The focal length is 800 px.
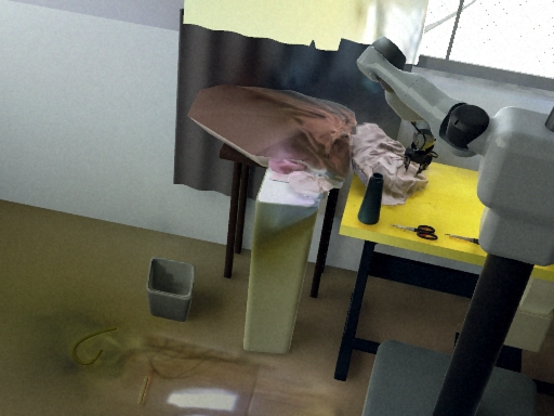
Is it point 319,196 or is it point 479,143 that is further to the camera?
point 319,196

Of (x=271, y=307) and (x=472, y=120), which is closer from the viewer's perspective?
(x=472, y=120)

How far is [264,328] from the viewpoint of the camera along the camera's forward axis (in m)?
3.052

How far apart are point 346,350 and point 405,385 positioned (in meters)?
0.427

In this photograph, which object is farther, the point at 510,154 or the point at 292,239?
the point at 292,239

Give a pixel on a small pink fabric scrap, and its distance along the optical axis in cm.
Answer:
[312, 182], 273.6 cm

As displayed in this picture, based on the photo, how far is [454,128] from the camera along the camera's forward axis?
2021mm

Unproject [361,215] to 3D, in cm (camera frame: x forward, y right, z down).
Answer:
(262.5, 27.8, 2.3)

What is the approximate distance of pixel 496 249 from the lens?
2147 millimetres

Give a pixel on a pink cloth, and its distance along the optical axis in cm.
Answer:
(278,164), 282.3 cm

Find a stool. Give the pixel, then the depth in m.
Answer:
[239,182], 3.151 m

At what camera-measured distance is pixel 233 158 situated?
2940 millimetres

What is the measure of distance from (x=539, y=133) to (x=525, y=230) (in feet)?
0.895

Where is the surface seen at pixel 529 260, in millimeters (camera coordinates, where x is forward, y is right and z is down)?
(2141, 674, 140)

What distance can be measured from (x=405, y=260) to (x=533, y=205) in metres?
1.036

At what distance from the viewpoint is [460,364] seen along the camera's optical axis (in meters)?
2.444

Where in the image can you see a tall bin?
[277,229]

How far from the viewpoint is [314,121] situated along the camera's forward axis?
2.861 meters

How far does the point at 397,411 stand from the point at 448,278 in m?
0.587

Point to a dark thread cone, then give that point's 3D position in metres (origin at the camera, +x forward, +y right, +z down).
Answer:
[373, 208], at (2.597, 0.313, 0.002)

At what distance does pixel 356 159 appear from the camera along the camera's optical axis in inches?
111.41

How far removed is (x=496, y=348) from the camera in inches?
93.35
